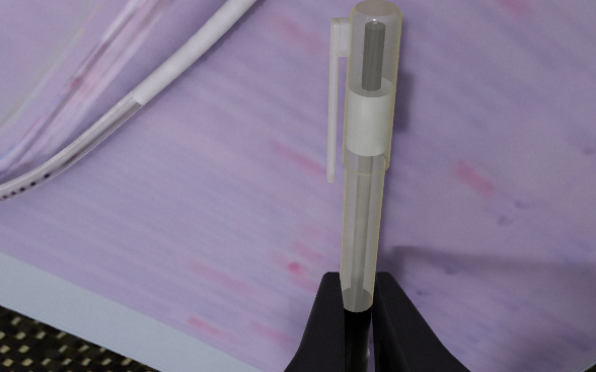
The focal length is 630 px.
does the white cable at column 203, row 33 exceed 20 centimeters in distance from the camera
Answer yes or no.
no
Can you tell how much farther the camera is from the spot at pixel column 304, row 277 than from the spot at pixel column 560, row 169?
about 2.1 centimeters
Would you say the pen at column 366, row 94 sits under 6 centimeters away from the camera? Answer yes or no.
no
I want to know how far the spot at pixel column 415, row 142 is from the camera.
about 13.8 centimeters
